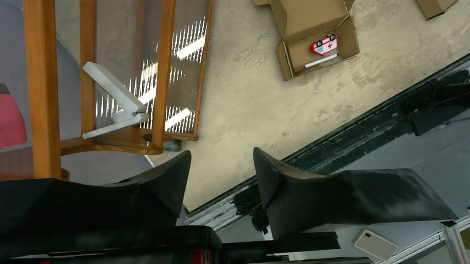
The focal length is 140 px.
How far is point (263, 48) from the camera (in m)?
0.40
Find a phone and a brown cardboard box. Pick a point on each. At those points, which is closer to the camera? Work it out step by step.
Phone: pixel (364, 242), depth ≈ 51.2 cm
Brown cardboard box: pixel (301, 25), depth ≈ 35.4 cm
Comparison: 35.4 < 51.2
Closer to the camera: brown cardboard box
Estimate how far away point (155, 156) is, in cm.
43.8
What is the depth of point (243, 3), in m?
0.38
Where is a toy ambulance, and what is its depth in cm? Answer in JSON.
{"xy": [332, 39], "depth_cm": 38.2}
